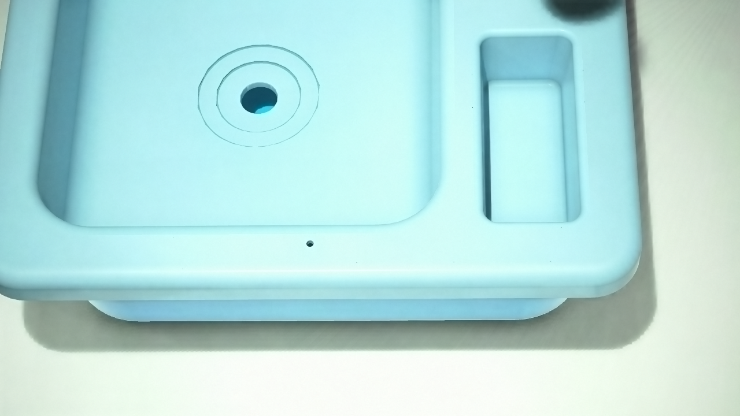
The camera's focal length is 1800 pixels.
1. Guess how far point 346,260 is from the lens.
About 711 millimetres.
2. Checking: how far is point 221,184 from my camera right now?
Close to 801 millimetres.
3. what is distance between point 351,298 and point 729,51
Looks like 262 millimetres.
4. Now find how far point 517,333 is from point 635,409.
Around 62 millimetres.
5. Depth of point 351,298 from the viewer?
About 721 millimetres.
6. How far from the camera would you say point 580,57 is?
Close to 756 millimetres.
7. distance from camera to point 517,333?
It's roughly 801 millimetres from the lens.
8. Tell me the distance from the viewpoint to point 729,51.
About 872 millimetres.
